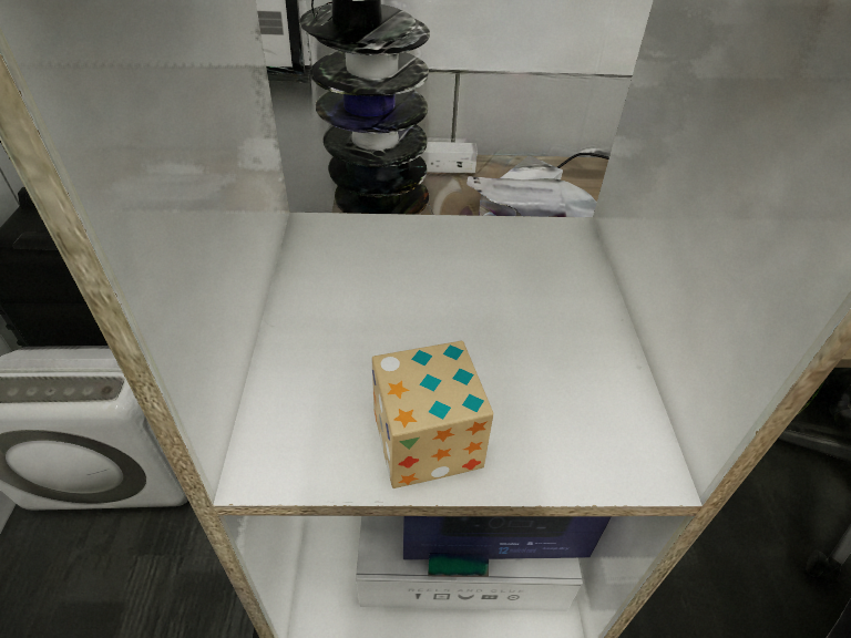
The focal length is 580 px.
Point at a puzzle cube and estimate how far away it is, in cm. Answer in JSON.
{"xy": [410, 393], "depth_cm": 32.6}
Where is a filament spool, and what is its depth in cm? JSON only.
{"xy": [342, 20], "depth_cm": 97.7}
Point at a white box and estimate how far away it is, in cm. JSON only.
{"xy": [392, 585], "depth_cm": 54.3}
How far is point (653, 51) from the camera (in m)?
0.421
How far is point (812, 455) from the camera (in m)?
1.659
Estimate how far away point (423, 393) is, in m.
0.326
